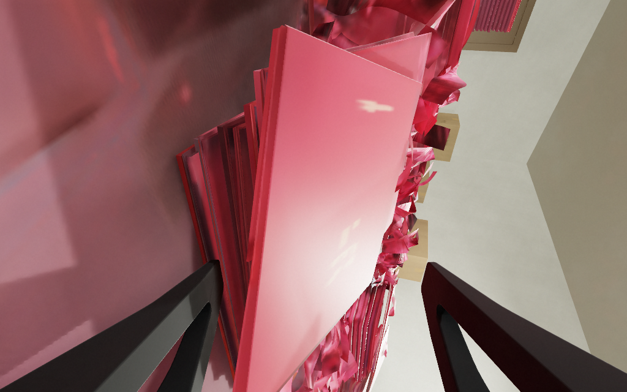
Which is more close to camera, the red paper gift bag @ <329, 184> or the point at <270, 242>? -> The point at <270, 242>.
Which is more close to camera, the point at <364, 163> or the point at <271, 135>? -> The point at <271, 135>.
Which is more close to camera, the point at <408, 33> or the point at <458, 51>? -> The point at <408, 33>.
Is the point at <428, 282> nearer than 20 cm to the camera or not? (Y/N) -> Y.
Guess how far the point at <443, 359> is from the lens. -> 10.1 cm.
